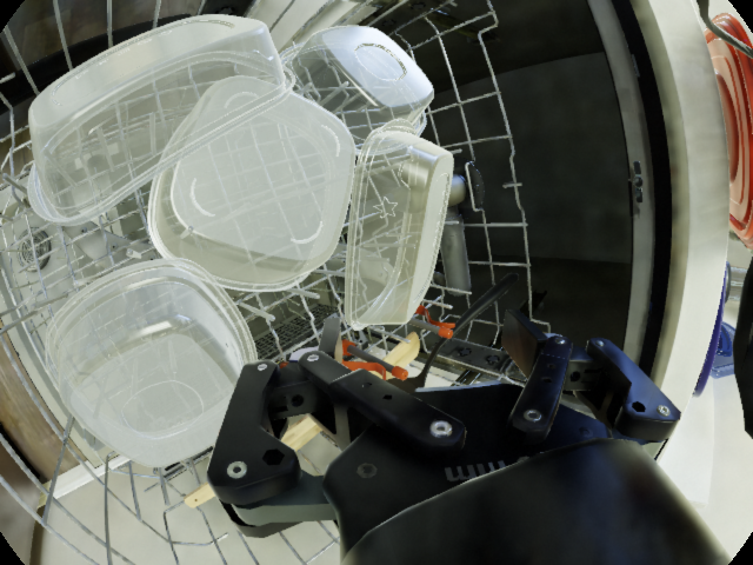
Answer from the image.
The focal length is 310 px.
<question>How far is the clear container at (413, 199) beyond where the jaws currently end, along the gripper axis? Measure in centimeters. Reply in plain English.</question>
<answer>In the pointing direction, the distance still to close between the jaws and the clear container at (413, 199) is 8.9 cm.</answer>
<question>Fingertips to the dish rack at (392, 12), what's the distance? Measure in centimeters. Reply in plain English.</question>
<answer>Distance from the fingertips to the dish rack at (392, 12): 35.3 cm.</answer>
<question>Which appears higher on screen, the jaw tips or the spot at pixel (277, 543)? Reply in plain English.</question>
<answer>The jaw tips are higher in the 2D image.</answer>
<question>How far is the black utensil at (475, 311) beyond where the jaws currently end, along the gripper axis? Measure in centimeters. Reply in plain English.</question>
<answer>In the pointing direction, the distance still to close between the jaws and the black utensil at (475, 311) is 21.1 cm.</answer>
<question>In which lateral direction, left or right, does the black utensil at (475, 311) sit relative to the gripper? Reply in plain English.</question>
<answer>From the hand's current position, the black utensil at (475, 311) is to the right.</answer>
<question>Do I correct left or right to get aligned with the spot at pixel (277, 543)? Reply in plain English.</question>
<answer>Relative to my fingers, the spot at pixel (277, 543) is on my left.</answer>
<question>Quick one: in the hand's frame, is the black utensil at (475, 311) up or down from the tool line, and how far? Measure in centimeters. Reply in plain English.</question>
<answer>The up/down offset of the black utensil at (475, 311) from the tool axis, in the gripper's own frame, is 8.7 cm down.</answer>
